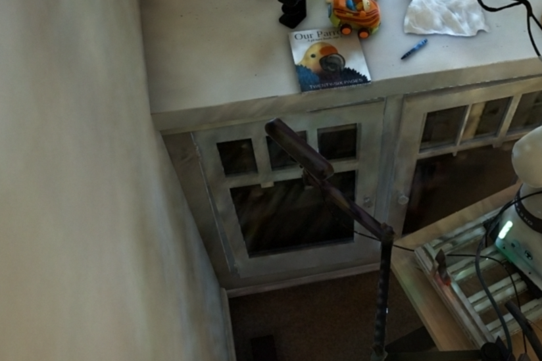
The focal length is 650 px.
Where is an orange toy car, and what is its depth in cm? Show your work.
Pixel: (346, 10)
Opposite edges: (328, 8), (380, 19)
Span in the image = sqrt((380 - 328)^2 + (19 - 8)^2) = 53 px
Physical span: about 12.3 cm
Distance from the camera = focal length * physical span / span in the image = 650 * 12.3 / 53 = 150.8 cm
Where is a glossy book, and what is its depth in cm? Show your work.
Pixel: (324, 60)
Opposite edges: (294, 64), (363, 54)
Span in the image = sqrt((363 - 294)^2 + (64 - 54)^2) = 70 px
Physical span: about 15.9 cm
Distance from the camera = focal length * physical span / span in the image = 650 * 15.9 / 70 = 147.6 cm
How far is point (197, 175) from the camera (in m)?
1.693
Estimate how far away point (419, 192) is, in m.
2.013
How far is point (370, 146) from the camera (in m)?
1.716
